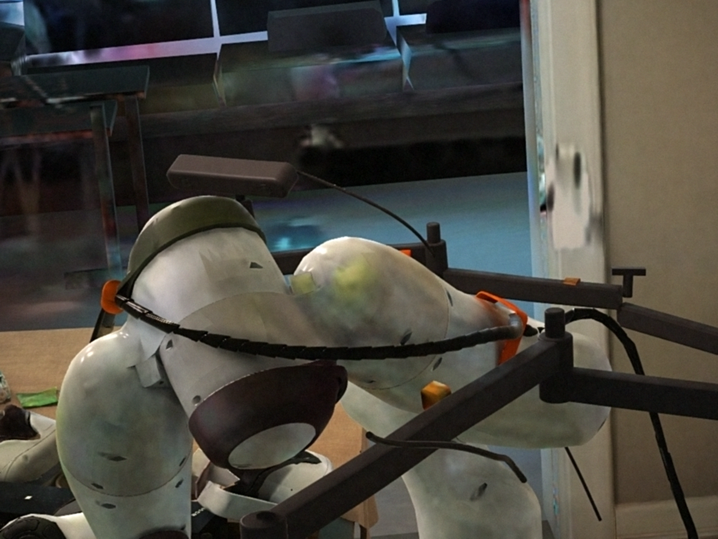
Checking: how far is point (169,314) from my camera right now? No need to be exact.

1.5 m

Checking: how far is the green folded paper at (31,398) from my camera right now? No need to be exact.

3.0 m

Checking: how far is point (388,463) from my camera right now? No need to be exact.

1.4 m

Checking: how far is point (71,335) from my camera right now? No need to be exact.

3.3 m

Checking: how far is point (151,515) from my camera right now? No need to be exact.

1.6 m

